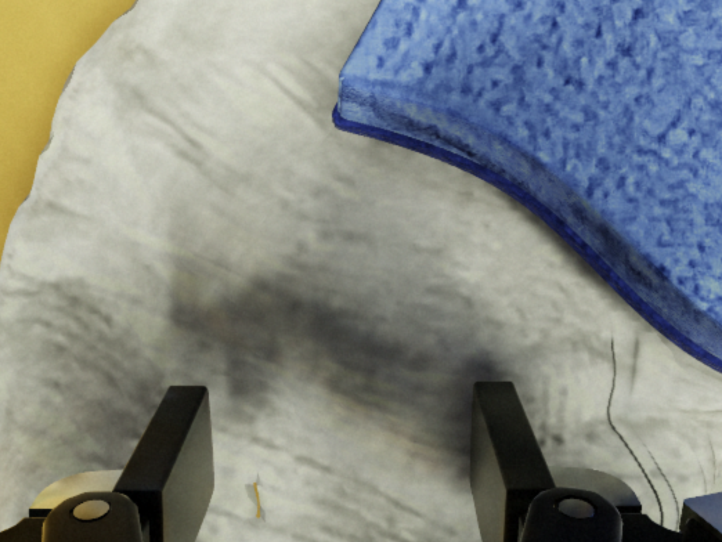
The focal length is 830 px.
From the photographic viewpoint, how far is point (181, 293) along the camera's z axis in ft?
0.558

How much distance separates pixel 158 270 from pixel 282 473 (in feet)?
0.163

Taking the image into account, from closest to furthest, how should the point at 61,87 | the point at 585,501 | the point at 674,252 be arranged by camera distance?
the point at 585,501, the point at 674,252, the point at 61,87

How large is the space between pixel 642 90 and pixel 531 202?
27mm

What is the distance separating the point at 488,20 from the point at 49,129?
0.336 ft

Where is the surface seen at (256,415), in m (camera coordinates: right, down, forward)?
(-0.022, 0.030, 0.173)

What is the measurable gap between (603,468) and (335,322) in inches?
2.23

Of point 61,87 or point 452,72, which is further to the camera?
point 61,87

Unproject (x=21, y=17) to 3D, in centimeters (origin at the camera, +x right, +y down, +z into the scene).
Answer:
(-7.7, -5.8, 18.8)

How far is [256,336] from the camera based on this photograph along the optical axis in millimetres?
164

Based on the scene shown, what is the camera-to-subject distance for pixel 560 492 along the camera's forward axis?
110 mm

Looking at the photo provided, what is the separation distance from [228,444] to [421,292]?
5.3cm

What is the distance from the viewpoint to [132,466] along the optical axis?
0.397 feet

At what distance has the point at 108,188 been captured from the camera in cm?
17.2

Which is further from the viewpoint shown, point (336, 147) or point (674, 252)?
point (336, 147)

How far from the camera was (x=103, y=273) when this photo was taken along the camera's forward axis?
0.176 m

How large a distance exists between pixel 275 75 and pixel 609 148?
69 millimetres

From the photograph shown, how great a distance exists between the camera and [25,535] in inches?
4.31

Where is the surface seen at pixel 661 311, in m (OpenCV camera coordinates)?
(0.052, 0.007, 0.142)

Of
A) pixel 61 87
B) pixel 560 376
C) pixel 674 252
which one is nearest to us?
pixel 674 252

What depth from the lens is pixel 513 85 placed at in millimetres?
137

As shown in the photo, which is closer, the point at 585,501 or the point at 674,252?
the point at 585,501

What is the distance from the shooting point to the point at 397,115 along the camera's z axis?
0.143 meters
